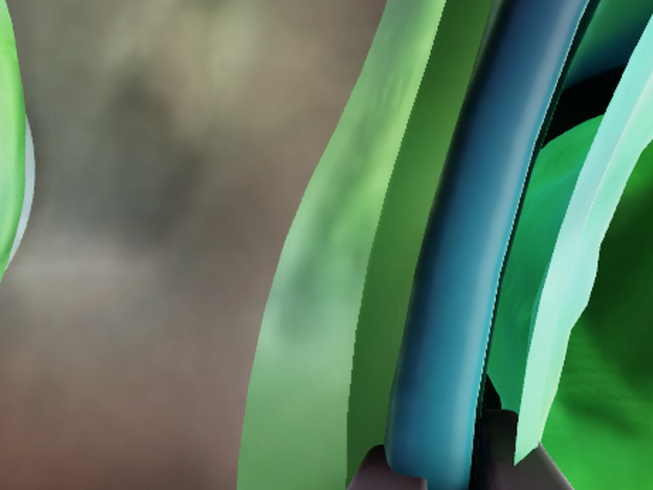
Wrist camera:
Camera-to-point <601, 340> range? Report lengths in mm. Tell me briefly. The camera is 367 mm from point <601, 340>.
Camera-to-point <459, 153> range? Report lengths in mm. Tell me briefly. The camera is 98 mm from point <459, 153>.
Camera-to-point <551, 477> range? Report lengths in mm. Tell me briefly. The camera is 96 mm from point <551, 477>.
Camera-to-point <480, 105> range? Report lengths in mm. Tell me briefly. The camera is 98 mm from point <480, 105>.
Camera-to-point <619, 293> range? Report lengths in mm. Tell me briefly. The camera is 371 mm from point <619, 293>.
